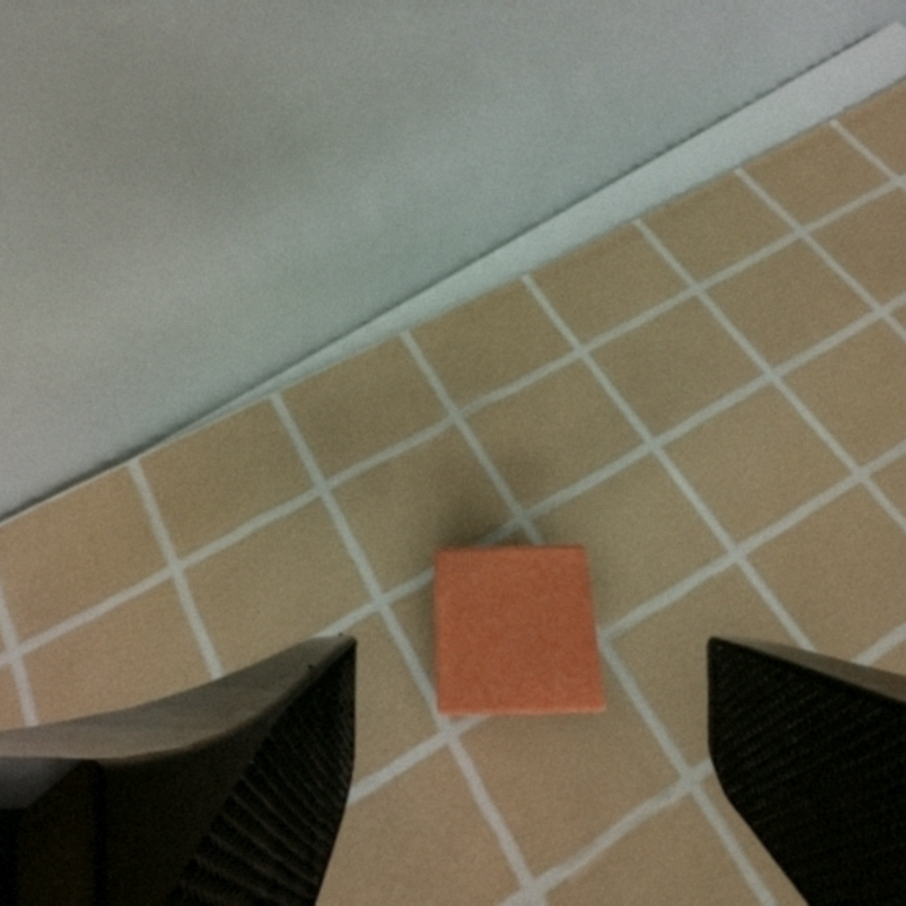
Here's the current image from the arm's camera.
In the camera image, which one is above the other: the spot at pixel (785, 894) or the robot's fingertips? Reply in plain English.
In the camera image, the robot's fingertips are above the spot at pixel (785, 894).

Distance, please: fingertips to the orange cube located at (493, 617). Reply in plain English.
Something like 0.027 m.

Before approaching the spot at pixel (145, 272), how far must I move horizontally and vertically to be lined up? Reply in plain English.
You'd go 0.086 m left and 0.082 m up.

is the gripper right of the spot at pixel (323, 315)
yes

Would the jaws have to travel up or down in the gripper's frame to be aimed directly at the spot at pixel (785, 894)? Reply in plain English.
It's down.

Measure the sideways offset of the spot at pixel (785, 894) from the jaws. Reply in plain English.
Approximately 0.066 m right.

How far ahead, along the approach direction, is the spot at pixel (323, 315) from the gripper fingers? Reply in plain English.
The spot at pixel (323, 315): 0.095 m.

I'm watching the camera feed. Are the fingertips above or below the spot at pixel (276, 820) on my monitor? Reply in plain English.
In the picture, the fingertips are above the spot at pixel (276, 820).

